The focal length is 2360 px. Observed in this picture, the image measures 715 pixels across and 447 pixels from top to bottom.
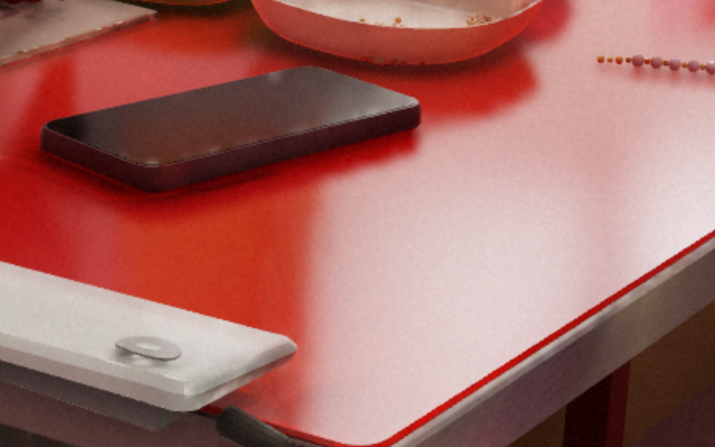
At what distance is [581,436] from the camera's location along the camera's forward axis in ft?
7.33

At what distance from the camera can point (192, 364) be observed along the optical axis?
0.72 metres

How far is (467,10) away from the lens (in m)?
1.18

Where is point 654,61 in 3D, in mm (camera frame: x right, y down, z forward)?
(140, -76, 1113)

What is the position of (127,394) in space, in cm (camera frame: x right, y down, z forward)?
(-7.0, 5.2, 71.5)

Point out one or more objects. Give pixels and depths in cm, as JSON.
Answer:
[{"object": "black cable", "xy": [263, 438], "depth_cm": 71.9}, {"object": "black phone", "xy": [289, 105], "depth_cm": 99.9}]

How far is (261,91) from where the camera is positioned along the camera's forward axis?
1.02 metres

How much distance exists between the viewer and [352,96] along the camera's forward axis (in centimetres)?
101.6

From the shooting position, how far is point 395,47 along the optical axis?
1084mm

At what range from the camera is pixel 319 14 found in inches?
42.84

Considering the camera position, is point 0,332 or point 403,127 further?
point 403,127

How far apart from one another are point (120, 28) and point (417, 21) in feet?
0.48

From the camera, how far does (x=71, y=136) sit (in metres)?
0.95

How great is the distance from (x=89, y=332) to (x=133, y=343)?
0.02m

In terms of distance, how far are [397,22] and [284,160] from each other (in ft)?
0.71

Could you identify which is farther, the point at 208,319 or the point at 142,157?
the point at 142,157

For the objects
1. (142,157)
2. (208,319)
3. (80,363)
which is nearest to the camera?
(80,363)

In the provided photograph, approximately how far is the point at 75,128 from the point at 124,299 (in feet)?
0.62
